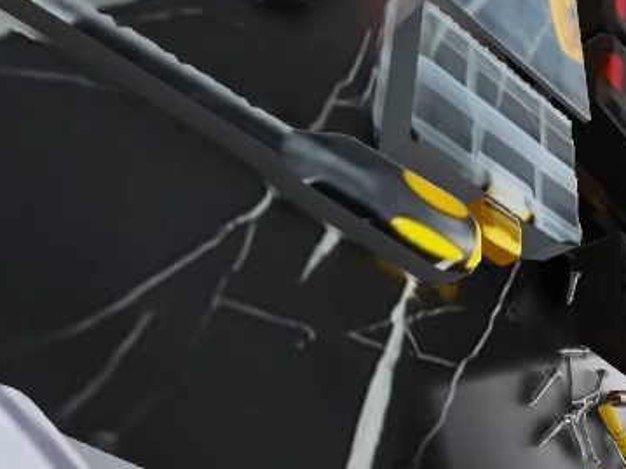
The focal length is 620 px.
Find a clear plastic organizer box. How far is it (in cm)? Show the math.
Location: (503, 168)
Edges: (390, 54), (580, 241)
Apparent span = sqrt((580 - 390)**2 + (241 - 54)**2) = 267 px
True span ~ 10.4 cm
Distance from the camera = focal length * true span / apparent span = 620 * 10.4 / 267 = 24.1 cm
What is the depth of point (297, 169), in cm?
17.0
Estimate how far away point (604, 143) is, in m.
0.30
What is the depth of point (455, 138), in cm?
21.3
